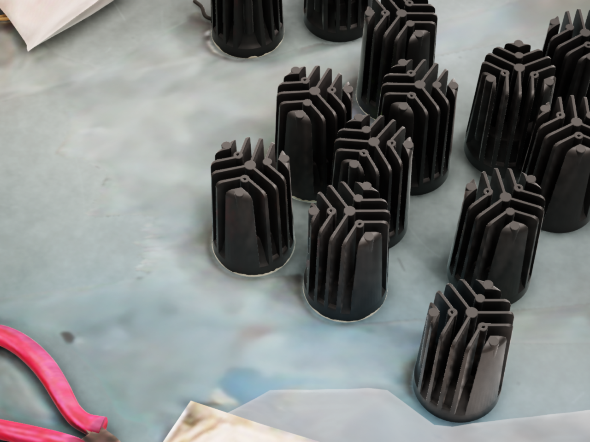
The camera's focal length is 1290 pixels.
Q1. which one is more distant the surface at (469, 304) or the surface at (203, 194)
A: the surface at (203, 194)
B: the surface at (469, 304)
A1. A

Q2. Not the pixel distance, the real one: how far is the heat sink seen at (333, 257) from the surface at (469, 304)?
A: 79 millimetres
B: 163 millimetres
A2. A

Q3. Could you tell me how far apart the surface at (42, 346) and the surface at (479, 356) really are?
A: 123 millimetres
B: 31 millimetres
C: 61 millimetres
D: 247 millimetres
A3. D

